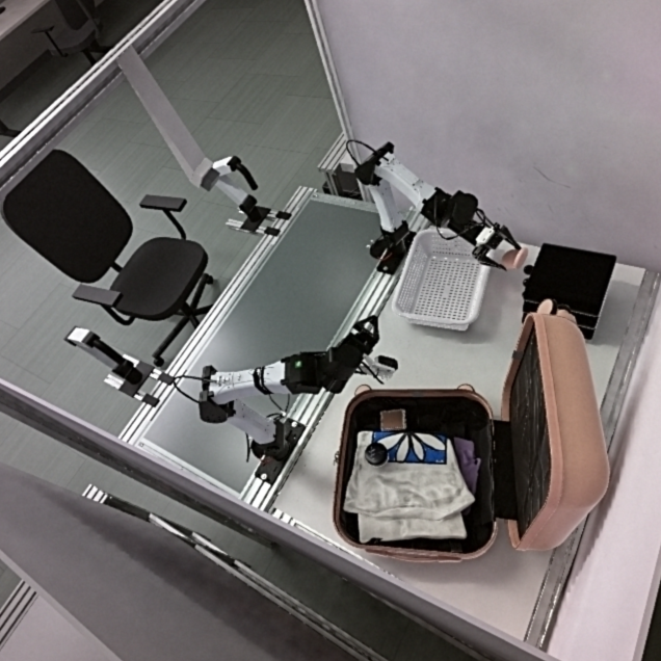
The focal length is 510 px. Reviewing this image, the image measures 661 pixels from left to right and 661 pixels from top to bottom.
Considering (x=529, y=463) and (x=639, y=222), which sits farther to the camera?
(x=639, y=222)

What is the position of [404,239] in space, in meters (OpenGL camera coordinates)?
(0.267, 0.327, -1.818)

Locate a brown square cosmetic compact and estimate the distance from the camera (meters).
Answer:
(394, 421), 1.426 meters

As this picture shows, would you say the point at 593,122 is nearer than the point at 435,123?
Yes

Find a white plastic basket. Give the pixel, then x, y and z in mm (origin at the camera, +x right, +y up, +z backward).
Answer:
[422, 239], at (313, 309, -1723)

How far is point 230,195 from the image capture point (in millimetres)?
2020

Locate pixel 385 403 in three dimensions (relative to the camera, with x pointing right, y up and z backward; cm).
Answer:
(15.7, -21.1, -145.4)

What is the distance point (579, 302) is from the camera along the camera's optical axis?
4.371ft

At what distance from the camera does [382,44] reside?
4.635ft

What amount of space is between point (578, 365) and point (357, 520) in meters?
0.71

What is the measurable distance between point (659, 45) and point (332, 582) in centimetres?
198.1

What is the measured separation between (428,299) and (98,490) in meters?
1.25

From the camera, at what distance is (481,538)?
4.066ft

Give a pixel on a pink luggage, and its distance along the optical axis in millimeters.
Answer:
[563,467], 831 millimeters

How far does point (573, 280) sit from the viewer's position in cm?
136.4

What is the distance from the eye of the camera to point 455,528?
4.004ft

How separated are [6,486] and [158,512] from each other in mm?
1649

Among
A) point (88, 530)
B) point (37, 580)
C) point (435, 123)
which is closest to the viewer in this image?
point (37, 580)

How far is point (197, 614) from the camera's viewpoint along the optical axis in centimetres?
76.8

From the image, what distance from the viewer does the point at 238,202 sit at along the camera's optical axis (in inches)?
79.86
